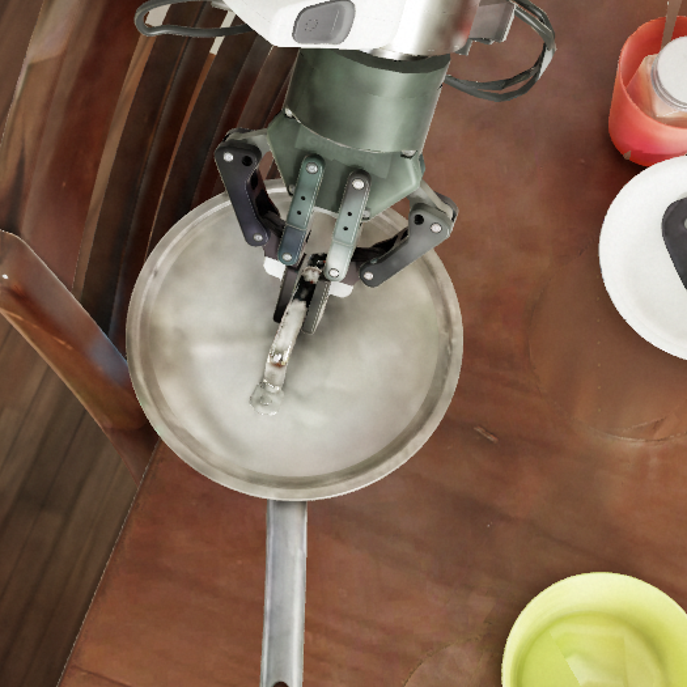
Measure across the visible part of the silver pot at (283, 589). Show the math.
Actual size ~ 2.2 cm
Edge pixels: (263, 616), (304, 618)
Apparent size = sqrt((304 - 263)**2 + (618 - 616)**2) = 41 px
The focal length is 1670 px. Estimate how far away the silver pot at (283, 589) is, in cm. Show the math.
Distance = focal length * actual size / apparent size = 1670 * 2.2 / 41 = 89.6 cm
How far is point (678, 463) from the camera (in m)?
1.02
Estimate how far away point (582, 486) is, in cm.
101.9
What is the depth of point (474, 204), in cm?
107.6
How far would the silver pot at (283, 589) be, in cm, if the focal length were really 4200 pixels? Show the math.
Distance = focal length * actual size / apparent size = 4200 * 2.2 / 41 = 225.4 cm
